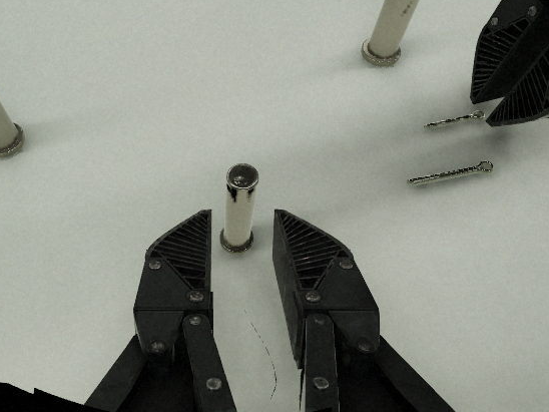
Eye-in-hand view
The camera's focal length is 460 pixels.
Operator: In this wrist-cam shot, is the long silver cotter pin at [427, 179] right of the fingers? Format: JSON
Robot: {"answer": true}
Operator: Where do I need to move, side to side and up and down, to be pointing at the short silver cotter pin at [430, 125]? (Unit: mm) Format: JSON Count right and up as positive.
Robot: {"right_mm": 120, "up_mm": 25}
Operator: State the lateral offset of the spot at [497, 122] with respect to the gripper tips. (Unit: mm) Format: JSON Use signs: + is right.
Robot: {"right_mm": 150}
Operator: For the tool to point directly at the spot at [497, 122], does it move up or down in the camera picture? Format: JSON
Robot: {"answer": "up"}
